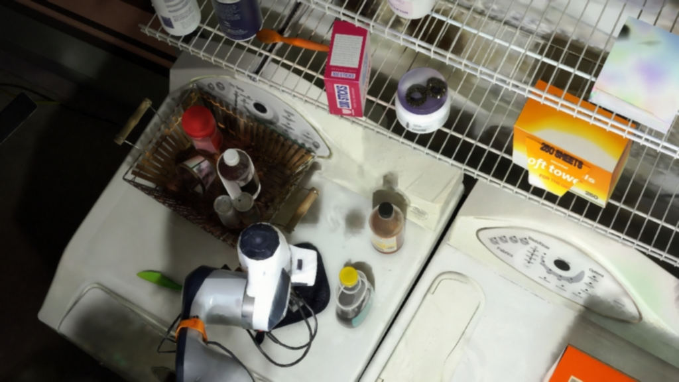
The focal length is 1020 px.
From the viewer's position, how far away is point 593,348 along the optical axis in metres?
2.01

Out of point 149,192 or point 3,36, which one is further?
point 3,36

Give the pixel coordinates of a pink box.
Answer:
[351, 68]

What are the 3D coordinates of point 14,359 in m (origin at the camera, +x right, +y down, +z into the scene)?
(-0.965, 0.500, 3.028)

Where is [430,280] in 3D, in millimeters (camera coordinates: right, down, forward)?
(185, 184, 2082)

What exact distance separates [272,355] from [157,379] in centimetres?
25.8

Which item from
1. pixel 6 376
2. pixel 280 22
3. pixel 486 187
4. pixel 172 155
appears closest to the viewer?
pixel 486 187

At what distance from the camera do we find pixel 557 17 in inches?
73.79

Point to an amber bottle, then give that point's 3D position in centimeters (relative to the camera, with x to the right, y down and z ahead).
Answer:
(394, 239), at (10.9, 9.5, 202.2)

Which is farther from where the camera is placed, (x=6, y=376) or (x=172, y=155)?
(x=6, y=376)

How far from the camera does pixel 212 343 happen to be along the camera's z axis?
158.4 centimetres

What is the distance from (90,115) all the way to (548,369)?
187.2cm

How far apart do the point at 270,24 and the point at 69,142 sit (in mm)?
1071

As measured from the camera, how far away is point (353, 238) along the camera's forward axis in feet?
7.00

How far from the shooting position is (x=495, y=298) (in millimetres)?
2058

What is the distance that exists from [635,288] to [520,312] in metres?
0.24

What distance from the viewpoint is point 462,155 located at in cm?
265.6

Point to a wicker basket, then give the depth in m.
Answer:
(232, 231), 2.150 m

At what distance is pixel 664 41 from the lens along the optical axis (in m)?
1.41

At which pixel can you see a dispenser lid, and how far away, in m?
(440, 330), 2.034 m

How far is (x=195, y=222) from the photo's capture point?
2076 millimetres
